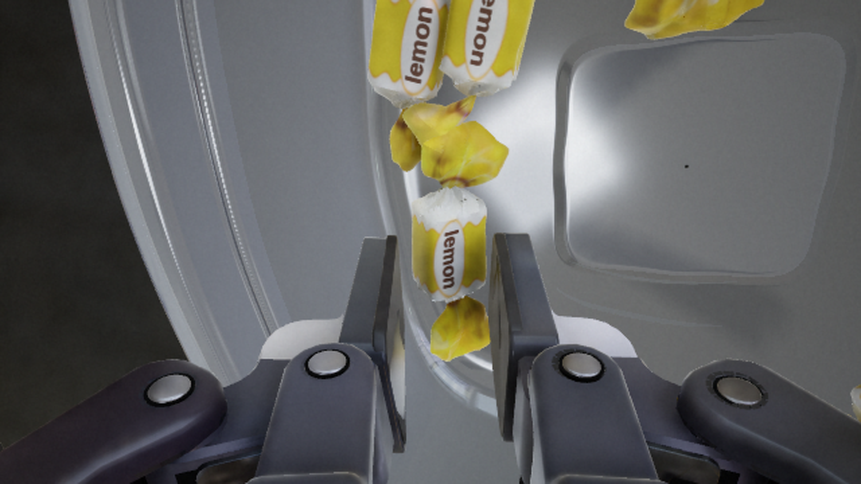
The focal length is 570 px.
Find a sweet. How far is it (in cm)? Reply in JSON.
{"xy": [456, 272], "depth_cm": 11.9}
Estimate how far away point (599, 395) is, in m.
0.07
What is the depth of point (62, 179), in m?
0.17
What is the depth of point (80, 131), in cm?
15.5
